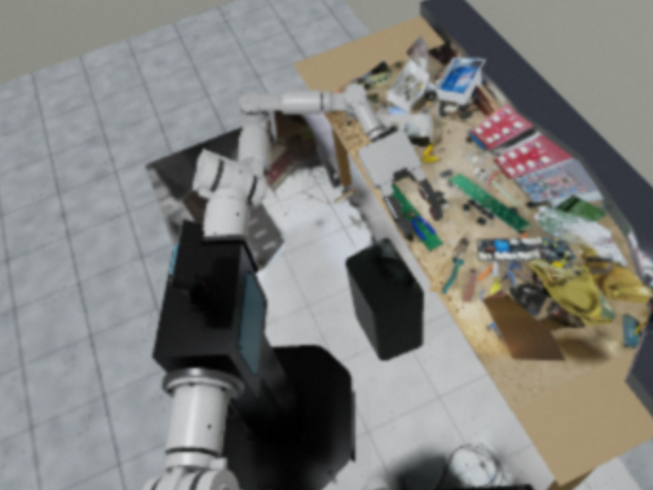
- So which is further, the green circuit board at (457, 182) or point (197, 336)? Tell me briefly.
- The green circuit board at (457, 182), it's more distant.
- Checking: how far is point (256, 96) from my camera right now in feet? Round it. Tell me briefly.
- Its depth is about 6 ft.
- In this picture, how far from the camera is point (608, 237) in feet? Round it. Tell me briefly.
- The camera is 5 ft from point (608, 237).
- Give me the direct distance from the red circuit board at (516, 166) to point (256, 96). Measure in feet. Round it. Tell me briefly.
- The distance is about 3 ft.
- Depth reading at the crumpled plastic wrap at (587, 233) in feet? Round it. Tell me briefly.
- Depth: 5 ft.
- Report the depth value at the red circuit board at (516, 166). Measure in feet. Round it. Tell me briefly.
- About 6 ft.
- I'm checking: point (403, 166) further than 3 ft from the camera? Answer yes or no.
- Yes
